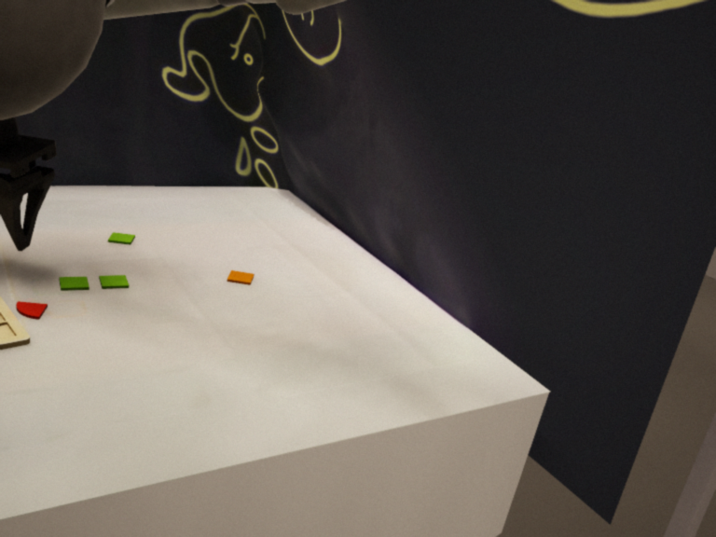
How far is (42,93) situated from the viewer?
0.196 meters

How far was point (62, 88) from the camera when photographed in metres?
0.204

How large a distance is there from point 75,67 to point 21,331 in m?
0.444

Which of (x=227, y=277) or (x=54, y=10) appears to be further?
(x=227, y=277)

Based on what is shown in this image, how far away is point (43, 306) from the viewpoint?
62.9 cm

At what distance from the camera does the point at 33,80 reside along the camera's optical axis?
188mm

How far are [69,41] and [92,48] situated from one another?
16 millimetres

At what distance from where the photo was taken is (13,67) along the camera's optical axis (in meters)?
0.180

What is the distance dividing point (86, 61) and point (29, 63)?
25 millimetres

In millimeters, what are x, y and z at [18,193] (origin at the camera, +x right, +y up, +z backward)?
(-297, 66, -610)

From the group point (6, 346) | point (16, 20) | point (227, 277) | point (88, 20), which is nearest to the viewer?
point (16, 20)

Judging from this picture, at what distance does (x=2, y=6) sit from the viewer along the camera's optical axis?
0.169m

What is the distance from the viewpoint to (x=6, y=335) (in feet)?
1.889

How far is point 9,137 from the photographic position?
61.3 centimetres

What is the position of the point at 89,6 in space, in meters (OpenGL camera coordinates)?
(-0.074, 0.072, -0.192)

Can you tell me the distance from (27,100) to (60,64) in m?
0.014

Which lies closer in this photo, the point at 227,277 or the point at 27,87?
the point at 27,87

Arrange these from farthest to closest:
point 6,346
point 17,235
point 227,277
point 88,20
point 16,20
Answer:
point 227,277
point 17,235
point 6,346
point 88,20
point 16,20

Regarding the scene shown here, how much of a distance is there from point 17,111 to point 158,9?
35.9 centimetres

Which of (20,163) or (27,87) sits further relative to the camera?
(20,163)

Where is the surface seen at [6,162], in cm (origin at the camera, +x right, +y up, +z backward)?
(-29.8, 8.9, -59.0)

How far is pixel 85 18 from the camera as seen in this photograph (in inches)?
7.55
